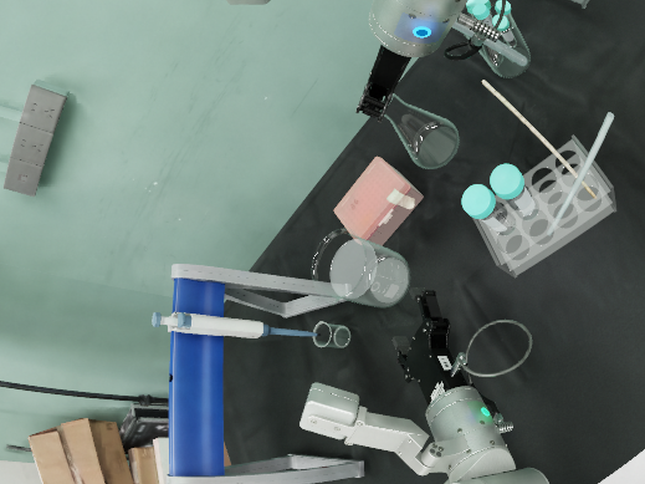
Work out how far the large clear beaker seen at (380, 280) is from the camera's viewpoint. Use centimeters. Round it.
Approximately 48 centimetres.

Let me know the depth of the pink box seen at (385, 190). Use centimeters. Round it.
Approximately 54 centimetres.

Distance from the long thin rod seen at (576, 184) to the large clear beaker seen at (380, 280)? Use centimeters. Round it.
Approximately 26 centimetres.

